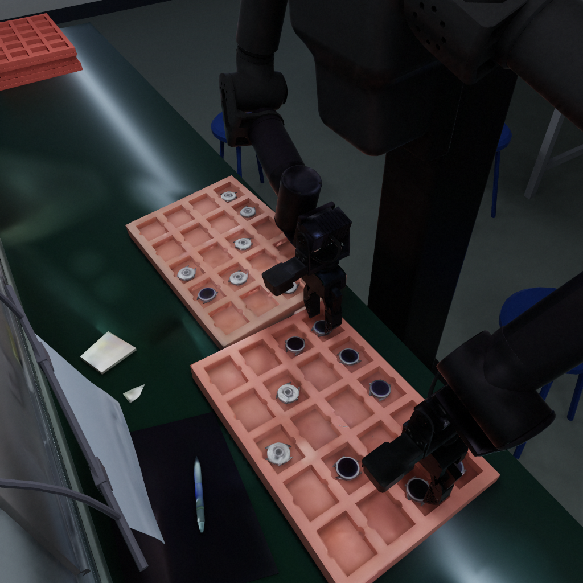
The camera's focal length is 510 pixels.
Which sits in front relative to the camera, the white rectangular block at (108,353) or the spot at pixel (558,39)?
A) the white rectangular block at (108,353)
B) the spot at pixel (558,39)
B) the spot at pixel (558,39)
How much larger is the depth of the spot at pixel (45,43) than that of the spot at pixel (276,566)?
A) 44.6 centimetres
B) 76.8 centimetres
C) 132.4 centimetres
C) 132.4 centimetres
Straight-line distance, the spot at pixel (45,43) to the white rectangular block at (108,353)?
A) 167.5 centimetres
B) 269.3 centimetres
A) 167.5 centimetres
What's the depth to the spot at pixel (101,439)?
A) 59.6 centimetres
B) 99.9 centimetres
A) 59.6 centimetres
What depth does the camera see the spot at pixel (363,180) at?
A) 286.9 centimetres
B) 142.0 centimetres
C) 579.6 centimetres
D) 1170.8 centimetres
A) 286.9 centimetres
